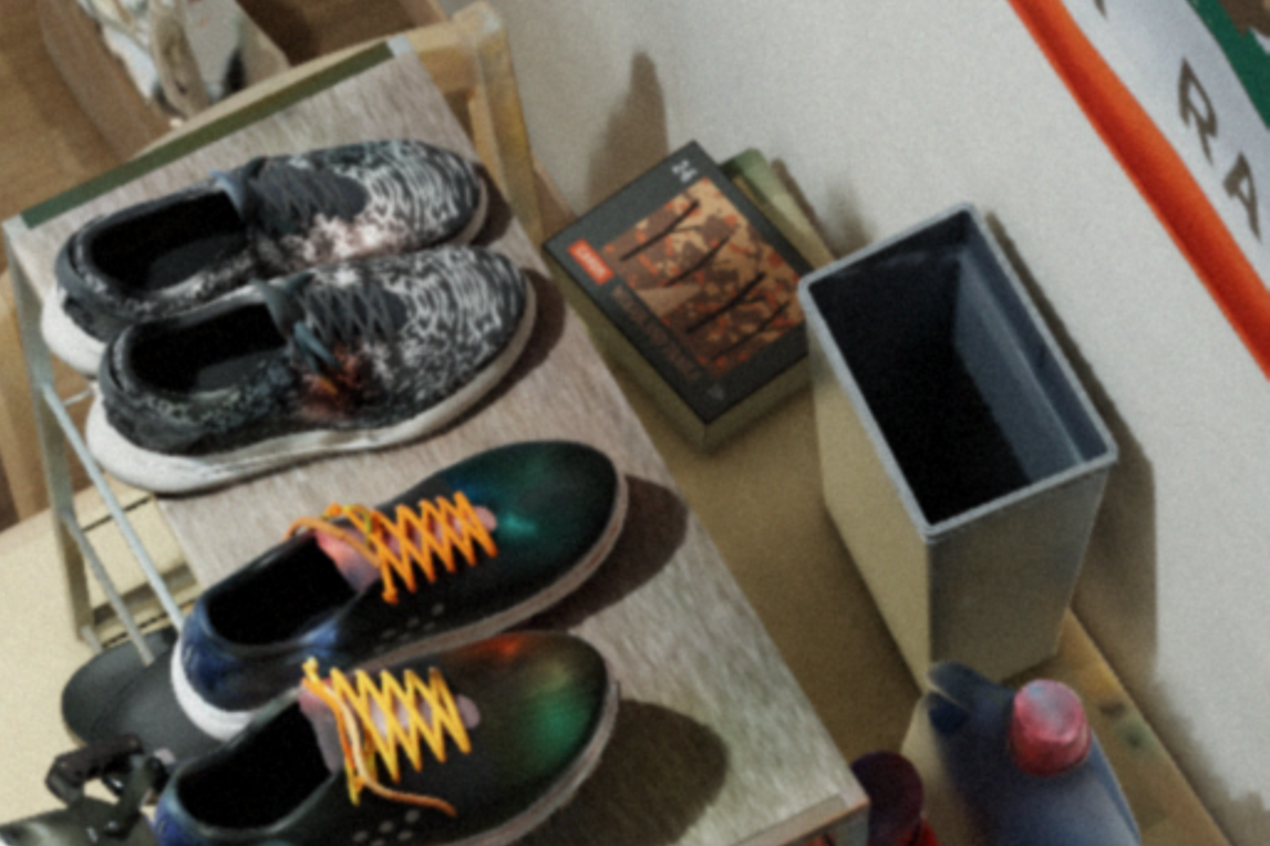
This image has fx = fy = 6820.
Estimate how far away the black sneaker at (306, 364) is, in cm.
435.9
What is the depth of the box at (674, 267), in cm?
516.0
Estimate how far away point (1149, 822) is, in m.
4.92
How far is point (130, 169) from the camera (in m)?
4.46
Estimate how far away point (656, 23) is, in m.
5.35
